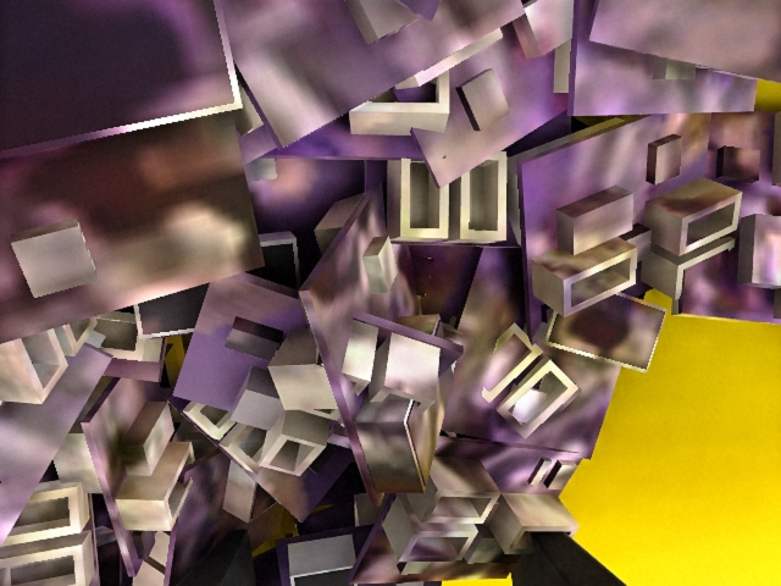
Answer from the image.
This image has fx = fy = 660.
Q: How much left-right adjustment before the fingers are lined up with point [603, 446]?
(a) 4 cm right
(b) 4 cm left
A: (a)
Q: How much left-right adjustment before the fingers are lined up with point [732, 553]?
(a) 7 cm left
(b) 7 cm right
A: (b)
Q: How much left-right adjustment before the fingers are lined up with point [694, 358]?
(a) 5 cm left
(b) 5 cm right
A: (b)
